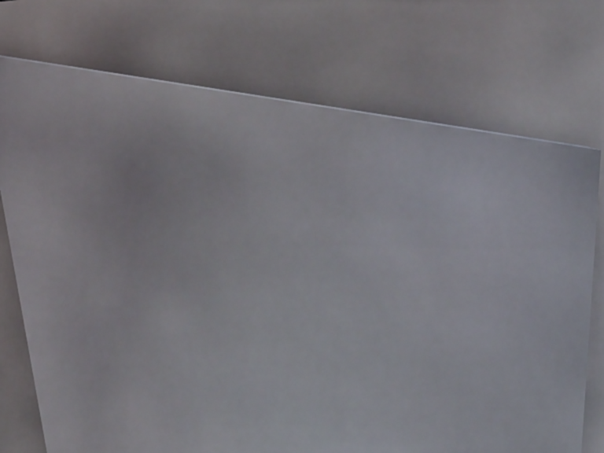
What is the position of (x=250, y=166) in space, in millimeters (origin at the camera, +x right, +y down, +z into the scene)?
(-6, -7, 76)

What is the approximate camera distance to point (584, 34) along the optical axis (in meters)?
0.087

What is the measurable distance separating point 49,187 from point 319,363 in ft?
0.134

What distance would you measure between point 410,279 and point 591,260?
2.3 centimetres

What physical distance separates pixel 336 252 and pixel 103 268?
1.17 inches

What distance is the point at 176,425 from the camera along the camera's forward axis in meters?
0.084

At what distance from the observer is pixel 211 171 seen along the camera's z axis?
76 mm

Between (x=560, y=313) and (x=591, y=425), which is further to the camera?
(x=591, y=425)

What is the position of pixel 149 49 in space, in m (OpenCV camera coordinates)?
(-0.021, -0.025, 0.087)

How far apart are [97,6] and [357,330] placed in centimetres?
5.7

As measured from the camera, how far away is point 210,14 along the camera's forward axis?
0.086 meters

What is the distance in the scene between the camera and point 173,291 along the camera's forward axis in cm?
7.9

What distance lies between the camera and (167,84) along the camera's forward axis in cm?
7.3

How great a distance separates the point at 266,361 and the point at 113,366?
0.020 metres

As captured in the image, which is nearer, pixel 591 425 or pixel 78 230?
pixel 78 230

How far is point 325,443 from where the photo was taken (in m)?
0.084

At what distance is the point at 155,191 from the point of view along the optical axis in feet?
0.250

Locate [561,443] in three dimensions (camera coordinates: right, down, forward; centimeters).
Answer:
(3.5, 2.9, 8.4)

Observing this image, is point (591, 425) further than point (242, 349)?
Yes

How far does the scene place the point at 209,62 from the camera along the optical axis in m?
0.087
